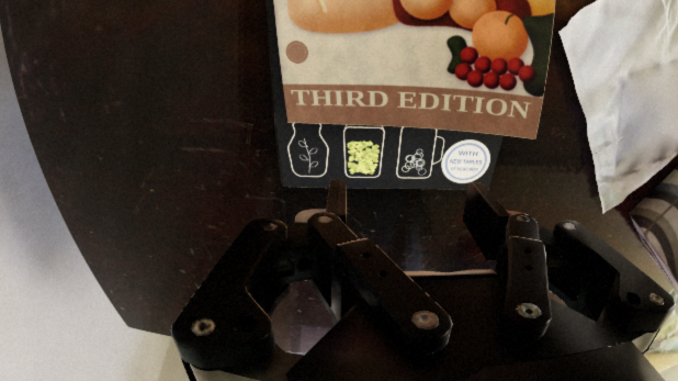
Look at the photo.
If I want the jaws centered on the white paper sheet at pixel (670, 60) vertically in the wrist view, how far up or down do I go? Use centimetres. I'd say 8.4 cm up.
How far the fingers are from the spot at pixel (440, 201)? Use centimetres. The spot at pixel (440, 201) is 12.3 cm away.
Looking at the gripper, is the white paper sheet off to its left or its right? The answer is right.
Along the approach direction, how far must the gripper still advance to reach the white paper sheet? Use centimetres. The white paper sheet: 6.6 cm.
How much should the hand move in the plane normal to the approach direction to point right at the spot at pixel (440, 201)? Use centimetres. It's 4.8 cm right and 5.4 cm down.
